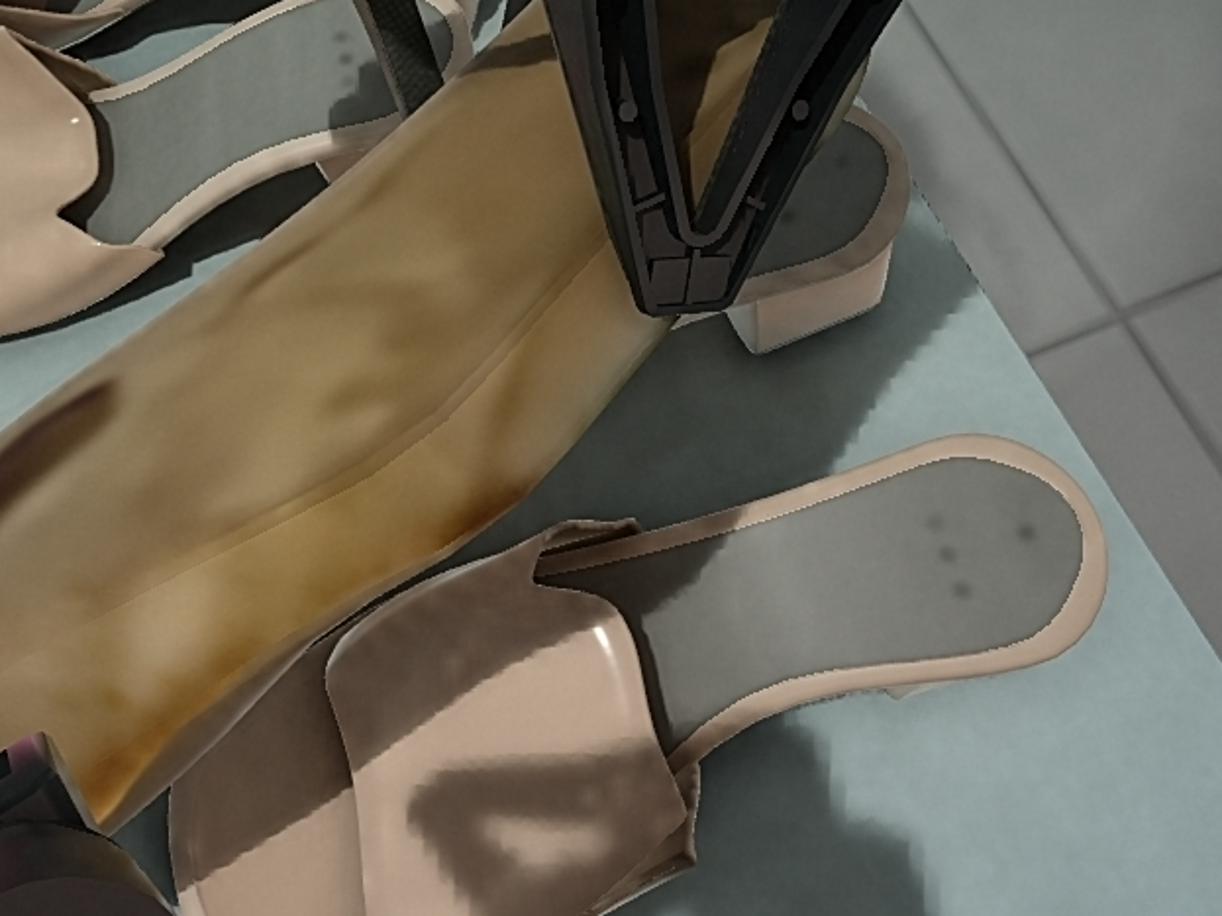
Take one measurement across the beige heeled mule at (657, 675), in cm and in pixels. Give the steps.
True span ≈ 23.7 cm
Edges: (182, 913), (1066, 471)
Span in pixels = √((1066 - 182)² + (913 - 471)²) = 988 px
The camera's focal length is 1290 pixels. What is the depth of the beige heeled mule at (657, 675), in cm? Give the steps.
Depth = focal length × true span / span in pixels = 1290 × 23.7 / 988 = 30.9 cm
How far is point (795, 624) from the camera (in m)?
0.309
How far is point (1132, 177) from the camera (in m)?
1.260
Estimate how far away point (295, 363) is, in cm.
19.1
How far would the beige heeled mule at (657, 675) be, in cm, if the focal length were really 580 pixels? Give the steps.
Depth = focal length × true span / span in pixels = 580 × 23.7 / 988 = 13.9 cm
